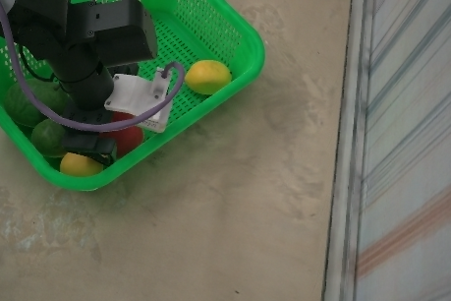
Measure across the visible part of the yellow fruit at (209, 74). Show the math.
Real size ≈ 5.9 cm
Edges: (194, 91), (221, 63)
Size in pixels = sqrt((221 - 194)^2 + (91 - 63)^2) = 39 px
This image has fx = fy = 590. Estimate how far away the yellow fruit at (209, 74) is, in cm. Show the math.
Distance from the camera = focal length * real size / size in pixels = 590 * 5.9 / 39 = 89.3 cm
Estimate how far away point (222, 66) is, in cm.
89.2
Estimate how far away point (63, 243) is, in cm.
78.9
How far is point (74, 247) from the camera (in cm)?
78.9
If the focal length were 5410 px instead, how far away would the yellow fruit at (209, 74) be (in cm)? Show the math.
Distance from the camera = focal length * real size / size in pixels = 5410 * 5.9 / 39 = 818.4 cm
